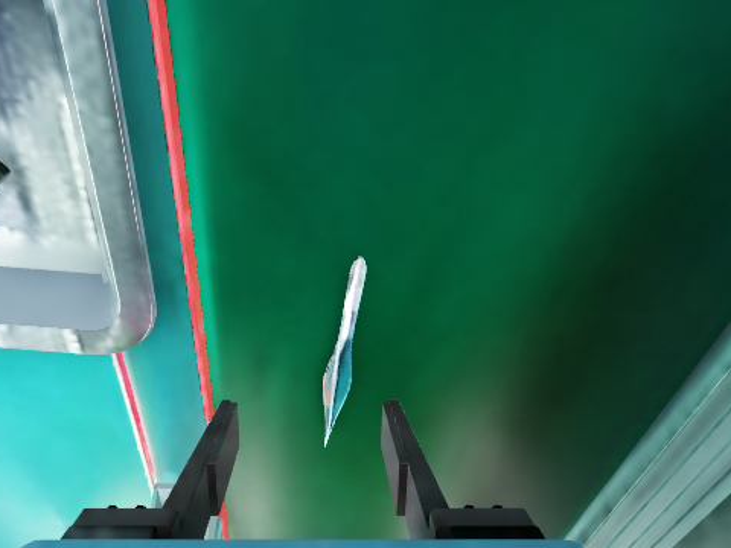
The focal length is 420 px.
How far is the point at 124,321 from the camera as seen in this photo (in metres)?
0.150

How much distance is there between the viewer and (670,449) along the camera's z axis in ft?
0.835

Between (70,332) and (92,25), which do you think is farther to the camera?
(70,332)

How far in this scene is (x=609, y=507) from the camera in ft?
0.959

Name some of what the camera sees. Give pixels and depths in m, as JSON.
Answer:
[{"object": "tweezers", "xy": [337, 395], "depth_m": 0.220}]

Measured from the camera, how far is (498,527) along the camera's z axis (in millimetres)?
115

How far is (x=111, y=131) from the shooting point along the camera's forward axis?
0.113m

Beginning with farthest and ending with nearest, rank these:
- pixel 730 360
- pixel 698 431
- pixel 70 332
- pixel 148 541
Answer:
pixel 698 431
pixel 730 360
pixel 70 332
pixel 148 541

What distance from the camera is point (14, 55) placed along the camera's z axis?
0.385 ft

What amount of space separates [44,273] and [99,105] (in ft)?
0.286

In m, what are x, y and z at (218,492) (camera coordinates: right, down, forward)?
(-0.053, 0.078, 0.146)

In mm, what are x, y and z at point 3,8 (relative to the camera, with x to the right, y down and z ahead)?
(-105, -77, 111)

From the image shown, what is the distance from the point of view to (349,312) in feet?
0.636

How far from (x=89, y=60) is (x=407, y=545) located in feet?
0.479

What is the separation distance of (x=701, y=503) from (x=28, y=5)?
0.417 m

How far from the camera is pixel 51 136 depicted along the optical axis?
13.1 centimetres

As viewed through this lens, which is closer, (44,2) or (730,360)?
(44,2)

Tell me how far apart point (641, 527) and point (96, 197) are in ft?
1.227
